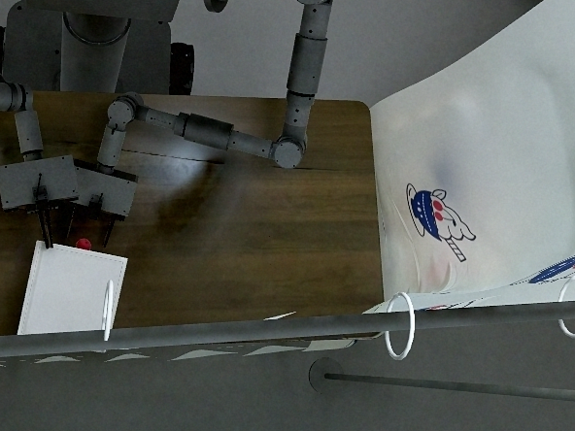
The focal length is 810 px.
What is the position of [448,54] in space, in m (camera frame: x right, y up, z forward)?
(0.594, 0.596, 3.047)

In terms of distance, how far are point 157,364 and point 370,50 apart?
1.343 meters

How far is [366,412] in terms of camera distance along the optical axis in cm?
273.5

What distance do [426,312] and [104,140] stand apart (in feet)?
3.663

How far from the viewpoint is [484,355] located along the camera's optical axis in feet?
9.466

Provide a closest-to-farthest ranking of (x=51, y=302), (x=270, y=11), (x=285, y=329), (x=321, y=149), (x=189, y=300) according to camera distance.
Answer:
(x=285, y=329)
(x=51, y=302)
(x=189, y=300)
(x=321, y=149)
(x=270, y=11)

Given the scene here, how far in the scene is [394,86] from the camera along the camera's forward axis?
9.726 feet

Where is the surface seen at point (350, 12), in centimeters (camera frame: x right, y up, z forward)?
(22.7, 74.1, 296.5)

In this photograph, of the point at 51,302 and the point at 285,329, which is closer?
the point at 285,329

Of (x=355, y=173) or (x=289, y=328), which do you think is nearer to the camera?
(x=289, y=328)

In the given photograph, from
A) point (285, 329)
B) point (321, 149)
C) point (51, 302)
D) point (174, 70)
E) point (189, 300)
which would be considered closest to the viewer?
point (285, 329)

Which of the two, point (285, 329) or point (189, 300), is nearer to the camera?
point (285, 329)

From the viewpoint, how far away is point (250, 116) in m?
2.006

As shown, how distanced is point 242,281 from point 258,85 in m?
1.077

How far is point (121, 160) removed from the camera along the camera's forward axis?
1.899m

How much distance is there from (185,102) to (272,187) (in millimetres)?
298

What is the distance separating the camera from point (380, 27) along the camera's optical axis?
298.9 cm

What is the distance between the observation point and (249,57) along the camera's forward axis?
111.32 inches

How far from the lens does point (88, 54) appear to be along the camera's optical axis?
1.876m

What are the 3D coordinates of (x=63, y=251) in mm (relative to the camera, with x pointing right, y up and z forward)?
(-449, -73, 1609)

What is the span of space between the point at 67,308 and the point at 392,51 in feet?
5.887

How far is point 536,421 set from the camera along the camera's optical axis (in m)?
2.898

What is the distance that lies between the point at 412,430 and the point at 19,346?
7.624ft
